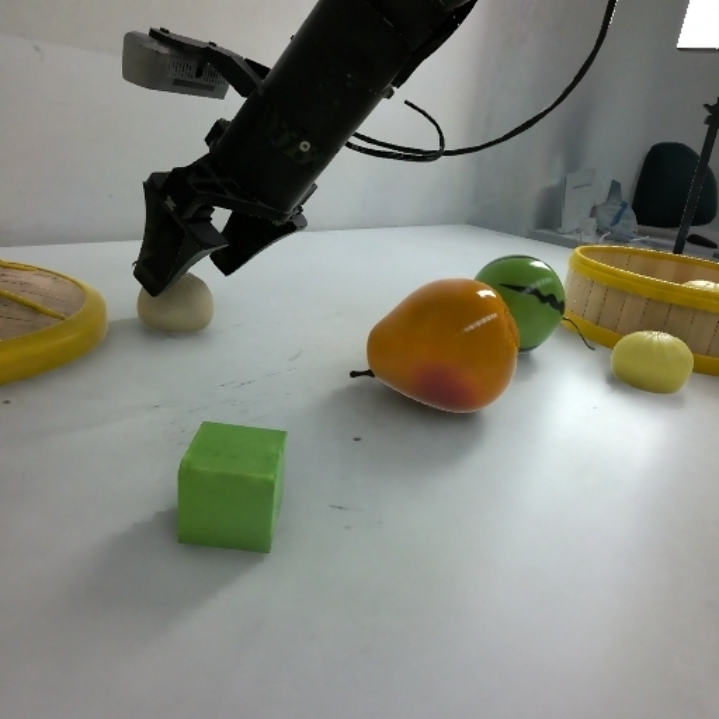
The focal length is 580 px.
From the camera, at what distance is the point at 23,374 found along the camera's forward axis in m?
0.32

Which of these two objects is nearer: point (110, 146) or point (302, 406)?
point (302, 406)

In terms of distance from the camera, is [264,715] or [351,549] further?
[351,549]

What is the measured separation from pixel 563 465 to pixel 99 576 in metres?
0.23

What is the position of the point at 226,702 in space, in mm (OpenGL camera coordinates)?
(-36, -94, -161)

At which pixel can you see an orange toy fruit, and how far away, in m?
(447,330), 0.313 m

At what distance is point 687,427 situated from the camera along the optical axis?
378 mm

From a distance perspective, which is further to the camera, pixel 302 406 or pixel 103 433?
pixel 302 406

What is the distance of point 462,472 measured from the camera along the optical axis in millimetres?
290

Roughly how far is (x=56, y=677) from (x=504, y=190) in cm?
129.1

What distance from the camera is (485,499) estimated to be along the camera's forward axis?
27.0 cm

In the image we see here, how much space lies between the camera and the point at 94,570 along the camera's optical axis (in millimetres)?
199

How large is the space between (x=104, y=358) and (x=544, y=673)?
11.55 inches

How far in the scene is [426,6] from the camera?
0.939 ft

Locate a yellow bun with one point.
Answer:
(634,367)

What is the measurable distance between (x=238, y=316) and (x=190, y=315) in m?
0.06

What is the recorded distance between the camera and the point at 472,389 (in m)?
0.32

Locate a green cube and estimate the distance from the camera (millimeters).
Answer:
(223, 497), 208 millimeters

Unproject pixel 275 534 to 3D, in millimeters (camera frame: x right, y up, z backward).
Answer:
(-33, -68, -228)

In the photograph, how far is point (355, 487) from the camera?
26.5 cm
